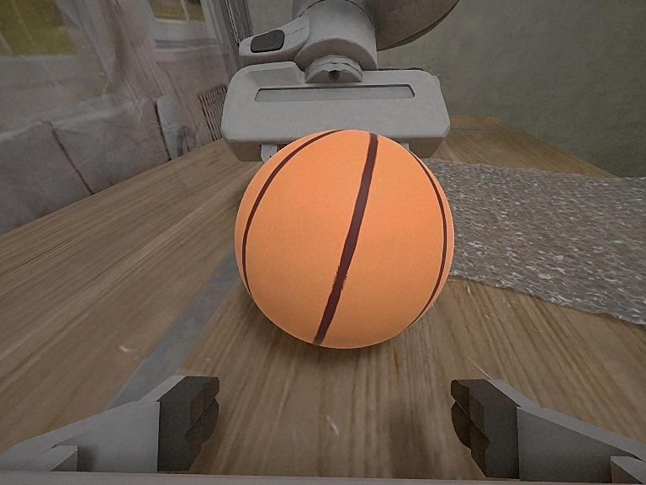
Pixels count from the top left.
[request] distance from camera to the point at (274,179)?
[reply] About 9.8cm.
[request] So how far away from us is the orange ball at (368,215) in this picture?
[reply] About 8.4cm.
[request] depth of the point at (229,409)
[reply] About 12.3cm.
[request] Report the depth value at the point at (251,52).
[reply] About 21.5cm.
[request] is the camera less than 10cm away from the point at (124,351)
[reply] No.
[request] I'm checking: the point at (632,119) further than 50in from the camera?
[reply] No.
